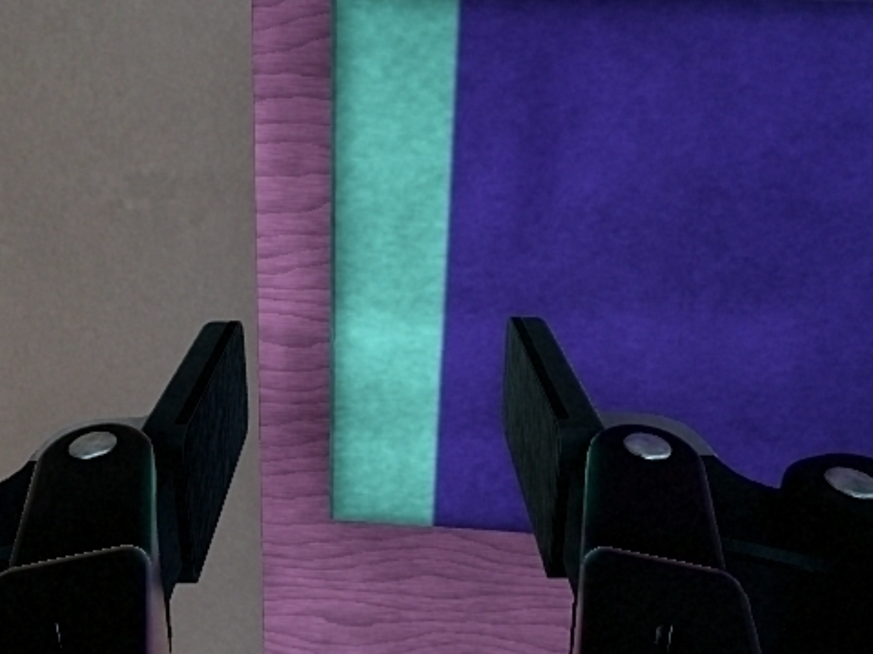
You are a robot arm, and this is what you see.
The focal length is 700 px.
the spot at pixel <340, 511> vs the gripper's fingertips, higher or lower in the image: lower
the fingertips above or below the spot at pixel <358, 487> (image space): above
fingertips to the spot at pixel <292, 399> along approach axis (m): 0.037
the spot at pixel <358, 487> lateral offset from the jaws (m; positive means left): 0.004
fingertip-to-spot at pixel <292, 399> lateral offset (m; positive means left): 0.020
